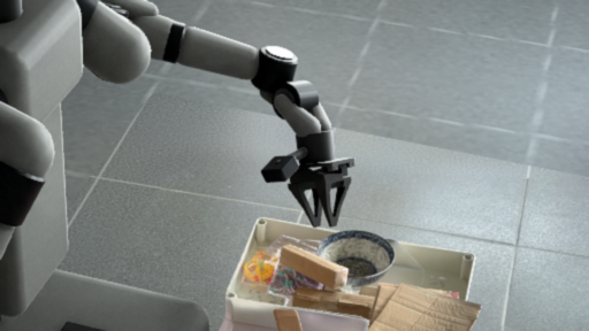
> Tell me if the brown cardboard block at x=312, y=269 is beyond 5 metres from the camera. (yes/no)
No.
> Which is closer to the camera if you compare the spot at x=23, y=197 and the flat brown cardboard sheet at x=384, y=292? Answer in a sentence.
Between the spot at x=23, y=197 and the flat brown cardboard sheet at x=384, y=292, the one more in the foreground is the spot at x=23, y=197.
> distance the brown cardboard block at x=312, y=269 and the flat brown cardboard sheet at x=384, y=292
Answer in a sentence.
The flat brown cardboard sheet at x=384, y=292 lies at a distance from the brown cardboard block at x=312, y=269 of about 0.15 metres.
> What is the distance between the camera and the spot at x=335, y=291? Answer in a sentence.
Measured from the camera, the spot at x=335, y=291 is 2.19 metres away.
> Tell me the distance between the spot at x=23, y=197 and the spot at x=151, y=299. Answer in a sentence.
The spot at x=23, y=197 and the spot at x=151, y=299 are 0.63 metres apart.
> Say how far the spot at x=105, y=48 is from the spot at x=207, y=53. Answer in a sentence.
A straight line from the spot at x=105, y=48 to the spot at x=207, y=53 would be 0.33 metres long.
